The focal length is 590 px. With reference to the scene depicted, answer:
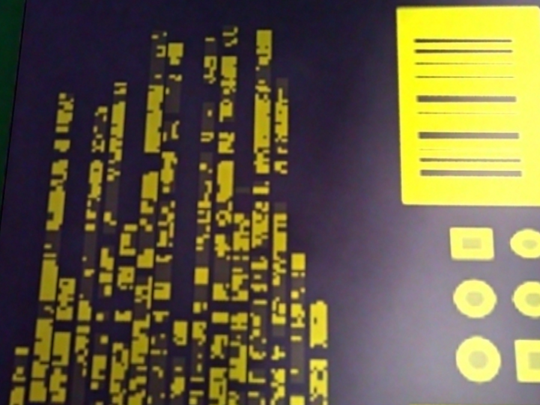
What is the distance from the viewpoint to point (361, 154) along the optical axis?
0.288 feet

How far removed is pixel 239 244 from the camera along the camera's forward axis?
0.280ft

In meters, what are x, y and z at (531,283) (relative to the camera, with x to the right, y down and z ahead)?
(0.037, 0.012, 0.083)

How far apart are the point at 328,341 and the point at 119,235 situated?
34 mm

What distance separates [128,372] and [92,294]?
12 mm

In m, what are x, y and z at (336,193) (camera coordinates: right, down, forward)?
(0.010, -0.001, 0.087)

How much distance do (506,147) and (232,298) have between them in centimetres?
4.6

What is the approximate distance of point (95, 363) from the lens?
0.269 feet

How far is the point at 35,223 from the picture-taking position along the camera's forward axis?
0.087 meters

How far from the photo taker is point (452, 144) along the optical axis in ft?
0.288

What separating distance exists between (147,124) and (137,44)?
1.4 centimetres

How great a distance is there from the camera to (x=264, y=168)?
8.8 cm

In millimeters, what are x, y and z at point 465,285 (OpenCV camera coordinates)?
(28, 12, 83)

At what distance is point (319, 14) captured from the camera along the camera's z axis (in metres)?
0.093

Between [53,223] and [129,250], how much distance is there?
0.48 inches

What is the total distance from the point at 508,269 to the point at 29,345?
0.069 meters

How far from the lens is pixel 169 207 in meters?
0.087

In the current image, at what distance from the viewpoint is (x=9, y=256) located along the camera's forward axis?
86mm
